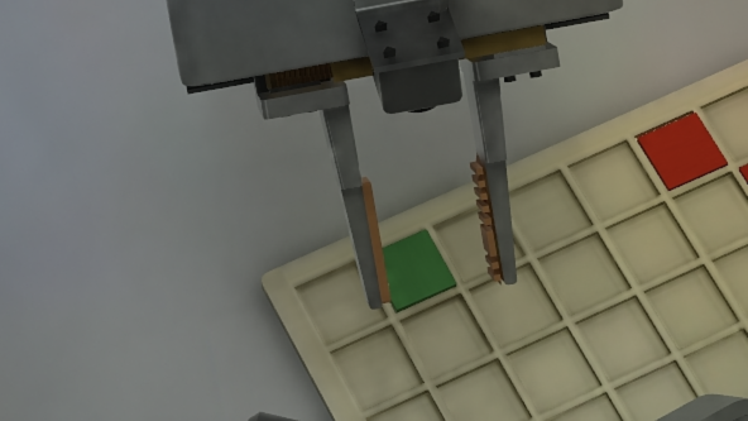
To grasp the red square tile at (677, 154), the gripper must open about 25 millimetres.
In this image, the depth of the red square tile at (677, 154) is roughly 1090 millimetres.
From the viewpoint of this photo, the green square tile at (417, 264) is 1072 millimetres away.
